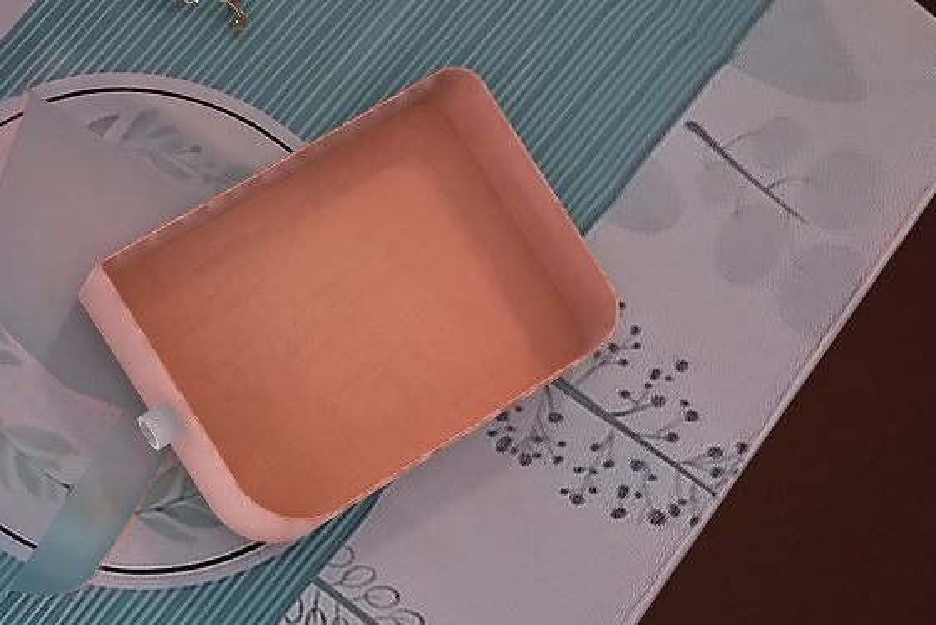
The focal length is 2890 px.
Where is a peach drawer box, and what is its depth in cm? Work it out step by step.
Location: (369, 285)
Endpoints: (144, 434), (547, 183)
Apparent size = √((547 - 144)² + (434 - 183)²) = 475 px
True size ≈ 20.3 cm
Distance = focal length · true size / apparent size = 2890 · 20.3 / 475 = 123.5 cm
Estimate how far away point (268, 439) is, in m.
1.192
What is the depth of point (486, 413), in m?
1.221
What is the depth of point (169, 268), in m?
1.195
